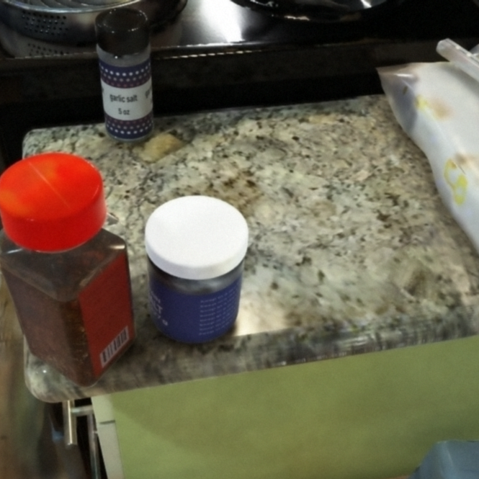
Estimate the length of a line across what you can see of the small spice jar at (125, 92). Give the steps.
Physical size ~ 4.4 cm
Edges: (102, 94), (151, 91)
Size in the image = sqrt((151 - 102)**2 + (94 - 91)**2) = 49 px
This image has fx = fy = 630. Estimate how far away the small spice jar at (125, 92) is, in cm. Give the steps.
Distance = focal length * physical size / size in the image = 630 * 4.4 / 49 = 56.6 cm
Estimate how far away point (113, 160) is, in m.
0.57
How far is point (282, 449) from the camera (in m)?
0.69
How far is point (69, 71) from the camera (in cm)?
56.2
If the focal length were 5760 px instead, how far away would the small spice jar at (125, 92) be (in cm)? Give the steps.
Distance = focal length * physical size / size in the image = 5760 * 4.4 / 49 = 517.2 cm
